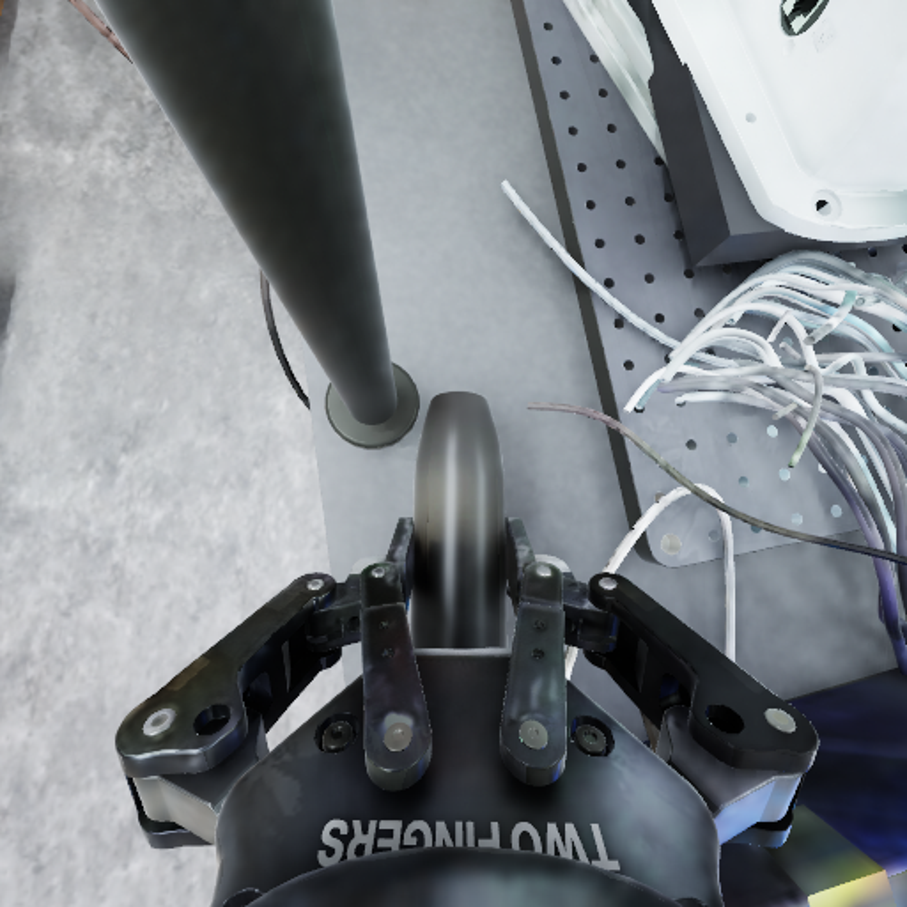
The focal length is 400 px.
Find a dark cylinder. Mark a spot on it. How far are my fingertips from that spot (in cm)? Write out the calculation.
Where the fingertips would meet: pixel (458, 538), depth ≈ 17.5 cm
Dark cylinder: pixel (452, 606), depth ≈ 14.6 cm
Forward = object depth - fingertip depth = 14.6 - 17.5 = -2.9 cm
Right of the fingertips ≈ -0.2 cm
Down from the fingertips ≈ 1.9 cm
Distance = sqrt(forward^2 + right^2 + down^2) = sqrt((-2.9)^2 + (-0.2)^2 + 1.9^2) = 3.5 cm
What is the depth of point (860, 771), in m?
0.169
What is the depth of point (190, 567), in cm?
104.2
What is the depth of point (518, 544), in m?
0.148
